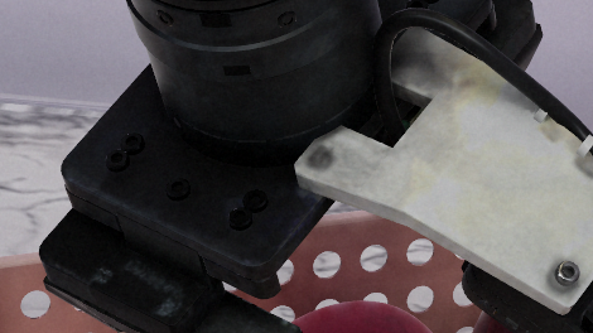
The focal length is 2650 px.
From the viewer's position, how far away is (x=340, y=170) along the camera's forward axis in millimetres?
625

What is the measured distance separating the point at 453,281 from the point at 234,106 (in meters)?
0.21

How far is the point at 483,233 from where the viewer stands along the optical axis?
2.018 ft

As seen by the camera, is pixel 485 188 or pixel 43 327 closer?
pixel 485 188

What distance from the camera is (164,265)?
0.65 meters

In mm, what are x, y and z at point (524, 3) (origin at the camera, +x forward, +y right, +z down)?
(682, 59, -42)

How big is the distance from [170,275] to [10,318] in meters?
0.14

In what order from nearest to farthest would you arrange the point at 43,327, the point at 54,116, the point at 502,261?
the point at 502,261 < the point at 43,327 < the point at 54,116

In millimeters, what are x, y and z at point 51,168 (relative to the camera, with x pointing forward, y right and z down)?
(1042, -97, 1)

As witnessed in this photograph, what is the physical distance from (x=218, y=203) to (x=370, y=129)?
41 millimetres

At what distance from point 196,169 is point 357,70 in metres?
0.05

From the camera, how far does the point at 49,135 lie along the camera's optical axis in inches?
42.22

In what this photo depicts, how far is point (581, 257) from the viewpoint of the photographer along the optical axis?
2.026ft

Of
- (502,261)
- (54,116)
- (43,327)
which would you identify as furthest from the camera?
(54,116)

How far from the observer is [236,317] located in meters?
0.65

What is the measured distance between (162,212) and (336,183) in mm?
44

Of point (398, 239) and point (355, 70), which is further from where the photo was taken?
point (398, 239)

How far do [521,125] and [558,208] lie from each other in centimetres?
2.2

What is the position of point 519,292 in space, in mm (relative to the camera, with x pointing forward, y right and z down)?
(621, 52, 29)

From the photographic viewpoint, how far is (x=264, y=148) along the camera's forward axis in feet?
2.07

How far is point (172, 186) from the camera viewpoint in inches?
25.07

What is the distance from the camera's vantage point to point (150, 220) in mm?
633
